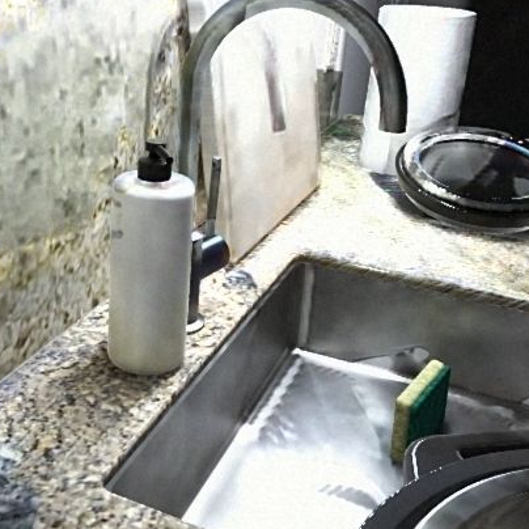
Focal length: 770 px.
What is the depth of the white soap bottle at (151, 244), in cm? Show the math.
True span ≈ 21.3 cm
Opposite edges: (147, 374), (155, 138)
Span in pixels = √((155 - 147)² + (374 - 138)²) = 236 px
Distance = focal length × true span / span in pixels = 770 × 21.3 / 236 = 69.5 cm
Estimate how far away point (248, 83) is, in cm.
96.8
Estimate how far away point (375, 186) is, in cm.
127.9
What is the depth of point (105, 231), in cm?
81.5
